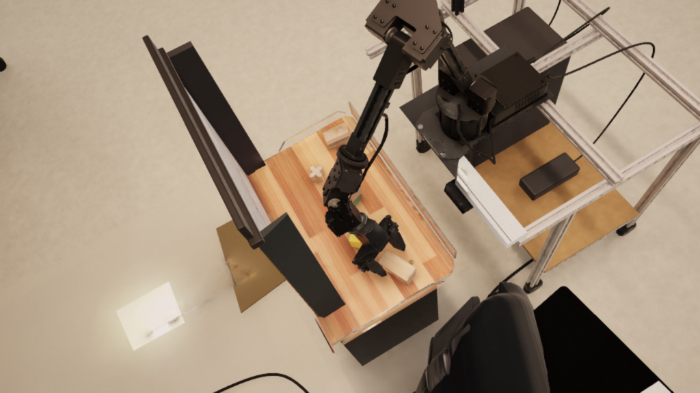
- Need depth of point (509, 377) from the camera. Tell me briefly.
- The estimated depth of point (509, 377) from the camera is 74.8cm.
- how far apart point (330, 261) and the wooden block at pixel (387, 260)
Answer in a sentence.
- Point (330, 261) and the wooden block at pixel (387, 260) sit about 11.0cm from each other.
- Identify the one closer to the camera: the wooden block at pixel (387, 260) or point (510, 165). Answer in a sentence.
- Checking the wooden block at pixel (387, 260) against point (510, 165), the one with less depth is the wooden block at pixel (387, 260).
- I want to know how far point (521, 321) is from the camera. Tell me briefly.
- From the viewpoint of this photo, point (521, 321) is 80.4cm away.
